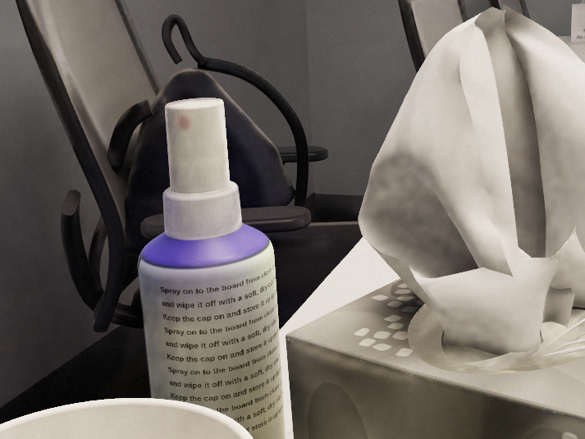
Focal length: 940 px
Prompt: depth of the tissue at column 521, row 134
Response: 12.4in.

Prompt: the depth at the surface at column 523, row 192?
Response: 12.6in.

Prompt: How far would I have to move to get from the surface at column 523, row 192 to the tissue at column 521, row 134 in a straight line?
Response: 0.8in.

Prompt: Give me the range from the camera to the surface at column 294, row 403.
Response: 11.4in.

